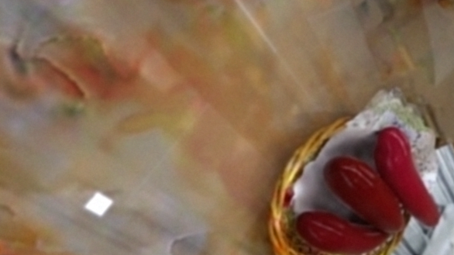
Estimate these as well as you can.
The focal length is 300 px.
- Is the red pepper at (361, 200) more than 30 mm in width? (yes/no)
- yes
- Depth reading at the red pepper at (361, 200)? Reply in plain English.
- As far as I can tell, the red pepper at (361, 200) is 272 mm from the camera.
